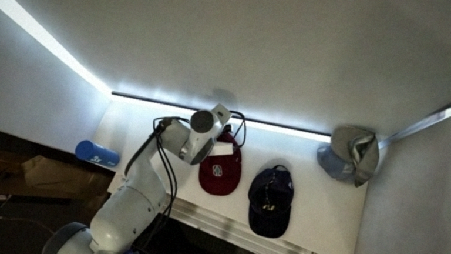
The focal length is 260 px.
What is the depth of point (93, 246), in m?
0.541
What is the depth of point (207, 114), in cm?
75.6
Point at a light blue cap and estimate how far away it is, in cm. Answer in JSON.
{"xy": [331, 164], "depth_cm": 103.2}
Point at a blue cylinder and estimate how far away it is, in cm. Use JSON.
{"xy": [107, 156], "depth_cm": 109.6}
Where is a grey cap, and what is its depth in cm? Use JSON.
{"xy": [355, 139], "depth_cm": 96.8}
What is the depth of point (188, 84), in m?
0.922
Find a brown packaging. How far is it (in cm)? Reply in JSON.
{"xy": [37, 174], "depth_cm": 129.1}
